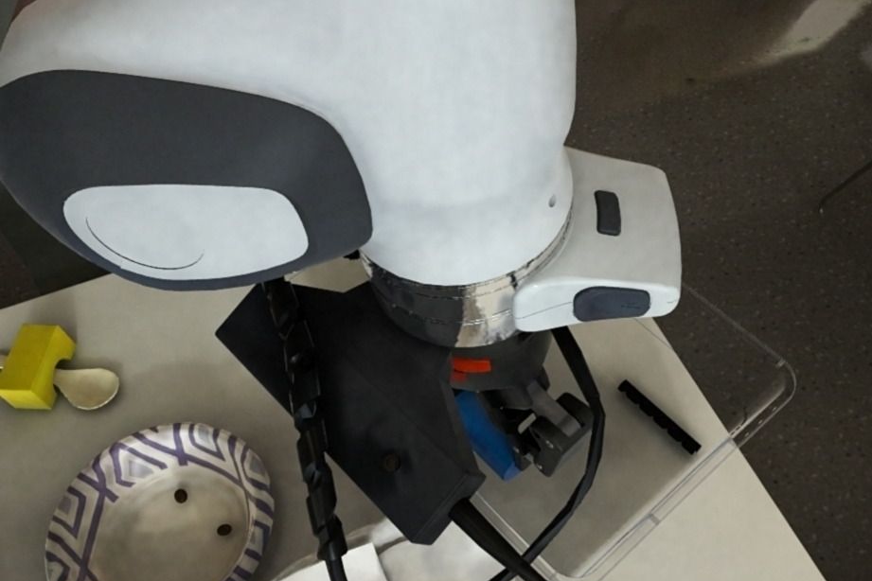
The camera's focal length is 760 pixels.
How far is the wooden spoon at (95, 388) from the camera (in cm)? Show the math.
Real size ≈ 4.5 cm
Edge pixels: (59, 388), (117, 388)
Size in pixels = 117 − 59 = 58 px
Depth = focal length × real size / size in pixels = 760 × 4.5 / 58 = 59.0 cm
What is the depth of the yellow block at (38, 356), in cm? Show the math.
Real size ≈ 6.9 cm
Edge pixels: (19, 407), (52, 324)
Size in pixels = √((52 − 19)² + (407 − 324)²) = 89 px
Depth = focal length × real size / size in pixels = 760 × 6.9 / 89 = 58.9 cm
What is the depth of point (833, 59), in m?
1.857
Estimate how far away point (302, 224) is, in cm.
22.1
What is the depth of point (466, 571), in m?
0.424
